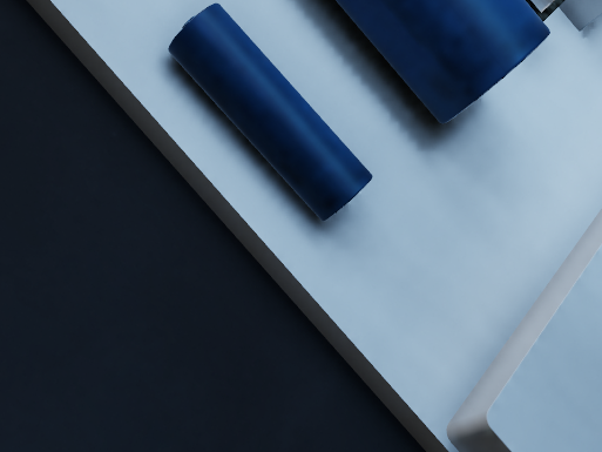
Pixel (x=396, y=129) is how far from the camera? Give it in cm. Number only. 22.6
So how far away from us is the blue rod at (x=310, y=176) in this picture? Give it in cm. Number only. 19.3
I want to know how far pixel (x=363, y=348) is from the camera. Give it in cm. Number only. 19.5
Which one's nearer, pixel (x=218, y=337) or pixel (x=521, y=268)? pixel (x=218, y=337)
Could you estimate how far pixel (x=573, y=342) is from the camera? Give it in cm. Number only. 20.8
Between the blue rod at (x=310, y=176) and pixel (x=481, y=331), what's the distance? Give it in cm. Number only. 5.8
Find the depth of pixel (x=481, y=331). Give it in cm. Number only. 21.4
